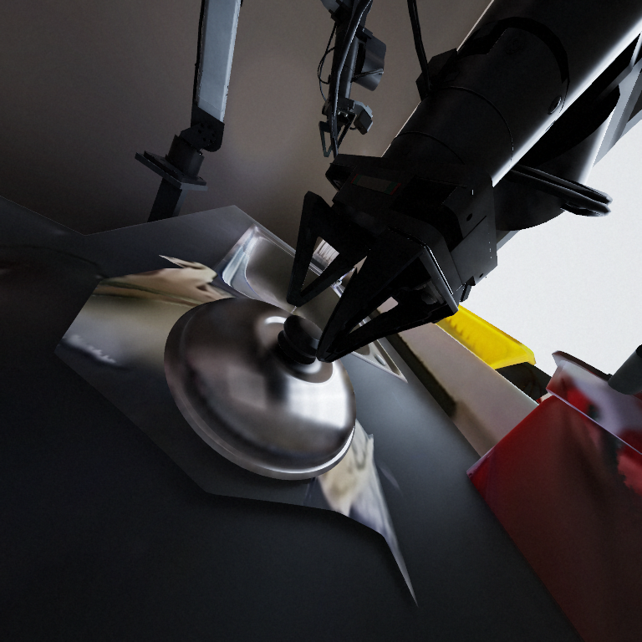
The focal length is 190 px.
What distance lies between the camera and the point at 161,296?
14.0cm

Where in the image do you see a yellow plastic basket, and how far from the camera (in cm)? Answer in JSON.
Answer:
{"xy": [496, 354], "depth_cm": 38.9}

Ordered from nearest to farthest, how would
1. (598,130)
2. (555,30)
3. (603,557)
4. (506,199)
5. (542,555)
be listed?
(555,30)
(598,130)
(506,199)
(603,557)
(542,555)

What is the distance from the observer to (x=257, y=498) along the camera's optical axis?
0.086 m

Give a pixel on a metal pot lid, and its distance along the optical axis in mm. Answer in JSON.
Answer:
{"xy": [296, 424], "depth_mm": 103}

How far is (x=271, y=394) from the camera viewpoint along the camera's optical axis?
103mm

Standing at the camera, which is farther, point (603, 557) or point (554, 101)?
point (603, 557)

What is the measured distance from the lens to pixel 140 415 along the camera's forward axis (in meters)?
0.082

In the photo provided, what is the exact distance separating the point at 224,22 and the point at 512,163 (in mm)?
627

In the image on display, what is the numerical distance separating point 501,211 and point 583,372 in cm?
20.6

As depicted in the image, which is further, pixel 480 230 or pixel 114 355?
pixel 114 355

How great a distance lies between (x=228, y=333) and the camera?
0.385ft

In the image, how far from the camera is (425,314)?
104 mm

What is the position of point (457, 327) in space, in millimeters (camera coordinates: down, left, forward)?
(15, -333, 454)

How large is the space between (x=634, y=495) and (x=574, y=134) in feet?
0.952

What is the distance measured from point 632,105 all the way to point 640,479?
28.3 centimetres

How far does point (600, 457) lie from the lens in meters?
0.178

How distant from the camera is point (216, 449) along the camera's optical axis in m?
0.085

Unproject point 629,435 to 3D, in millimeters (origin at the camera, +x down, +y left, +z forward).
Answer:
(105, -284, 172)
